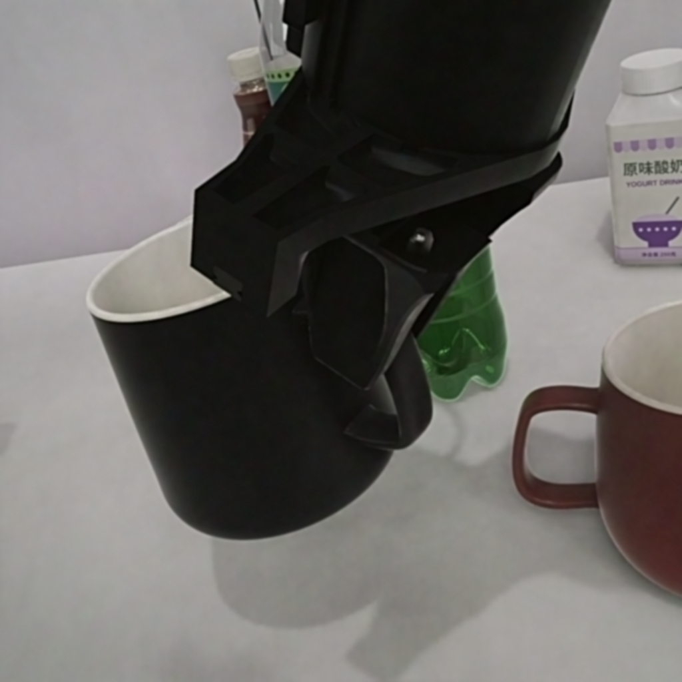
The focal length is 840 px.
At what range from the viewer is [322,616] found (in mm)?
349

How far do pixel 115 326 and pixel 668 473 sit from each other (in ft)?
0.608

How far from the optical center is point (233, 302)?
249 mm

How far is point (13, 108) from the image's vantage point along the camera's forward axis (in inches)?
30.72

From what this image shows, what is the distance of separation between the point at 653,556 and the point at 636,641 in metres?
0.032

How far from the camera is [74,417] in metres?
0.547

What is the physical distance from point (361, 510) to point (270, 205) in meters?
0.271

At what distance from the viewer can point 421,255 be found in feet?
0.604

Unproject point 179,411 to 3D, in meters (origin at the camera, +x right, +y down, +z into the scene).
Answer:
(-0.051, 0.022, 0.264)

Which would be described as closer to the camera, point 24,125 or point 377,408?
point 377,408

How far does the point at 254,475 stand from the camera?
0.889ft

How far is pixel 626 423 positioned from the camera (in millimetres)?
289

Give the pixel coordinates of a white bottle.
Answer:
[655,68]

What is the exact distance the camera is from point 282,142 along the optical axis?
167 millimetres

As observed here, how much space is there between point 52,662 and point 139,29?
1.758 ft

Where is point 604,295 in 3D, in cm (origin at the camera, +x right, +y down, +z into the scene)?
(16.4, -2.8, 52.5)

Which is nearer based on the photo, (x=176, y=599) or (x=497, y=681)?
(x=497, y=681)

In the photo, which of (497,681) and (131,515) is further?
(131,515)
